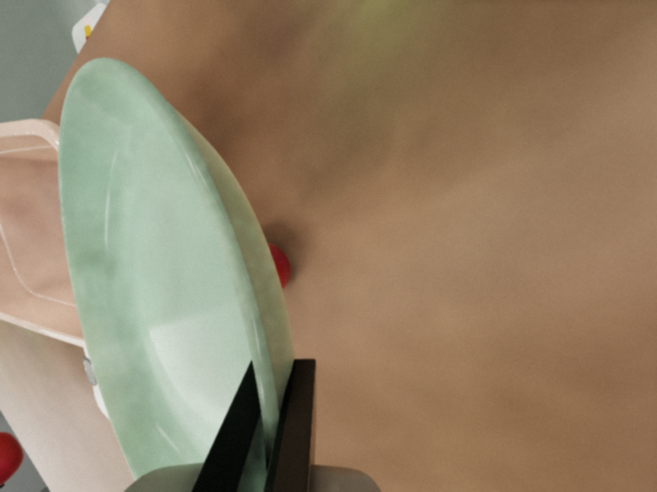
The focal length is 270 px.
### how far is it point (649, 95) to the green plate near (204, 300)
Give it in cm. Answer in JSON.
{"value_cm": 33.0}

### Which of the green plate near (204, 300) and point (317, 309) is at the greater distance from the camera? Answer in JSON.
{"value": "point (317, 309)"}

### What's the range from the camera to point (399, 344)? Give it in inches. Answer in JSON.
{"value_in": 12.6}

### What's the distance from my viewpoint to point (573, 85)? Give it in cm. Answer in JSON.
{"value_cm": 21.1}

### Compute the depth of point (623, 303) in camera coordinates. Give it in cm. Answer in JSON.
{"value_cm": 23.4}

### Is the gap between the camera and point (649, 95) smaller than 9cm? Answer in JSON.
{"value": false}

